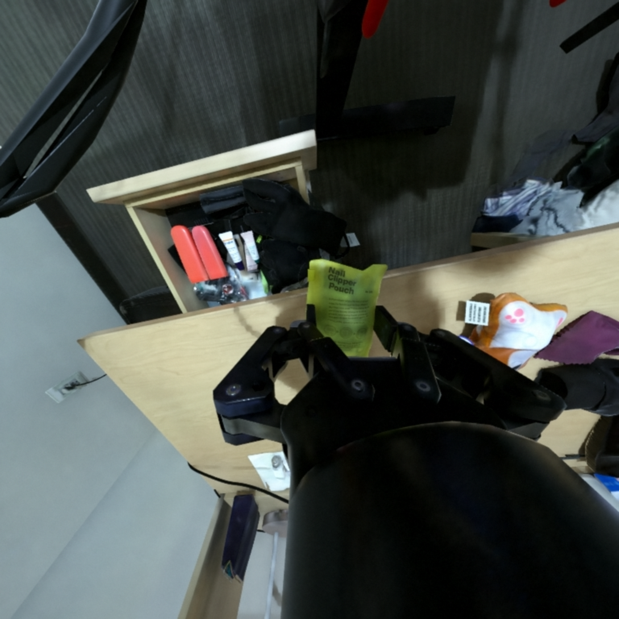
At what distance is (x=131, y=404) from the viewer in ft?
3.37

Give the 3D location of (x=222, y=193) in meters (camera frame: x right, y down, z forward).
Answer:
(-0.158, -0.211, 0.336)

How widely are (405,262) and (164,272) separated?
102.4 centimetres

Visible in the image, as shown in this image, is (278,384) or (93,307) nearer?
(278,384)

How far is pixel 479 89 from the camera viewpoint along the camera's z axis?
0.70m

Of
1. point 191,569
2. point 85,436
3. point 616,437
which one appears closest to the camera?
point 616,437

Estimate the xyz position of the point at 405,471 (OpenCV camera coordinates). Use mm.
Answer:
(17, 29, 33)

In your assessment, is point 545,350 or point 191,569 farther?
point 191,569

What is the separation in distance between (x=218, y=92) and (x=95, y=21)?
1060 mm

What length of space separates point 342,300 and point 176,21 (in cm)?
122.4

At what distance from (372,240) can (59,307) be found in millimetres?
1480

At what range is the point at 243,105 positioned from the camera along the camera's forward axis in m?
0.74

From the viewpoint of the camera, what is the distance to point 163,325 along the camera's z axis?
29.5 cm

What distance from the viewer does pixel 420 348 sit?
0.308 ft

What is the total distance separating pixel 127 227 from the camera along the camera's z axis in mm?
948

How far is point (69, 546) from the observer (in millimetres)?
715

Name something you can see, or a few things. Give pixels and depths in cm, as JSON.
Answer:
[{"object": "round disc", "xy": [279, 519], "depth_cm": 52.9}, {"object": "dark blue container", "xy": [238, 518], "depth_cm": 47.5}, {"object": "black gloves", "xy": [307, 238], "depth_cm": 31.9}]

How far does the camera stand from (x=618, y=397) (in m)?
0.27
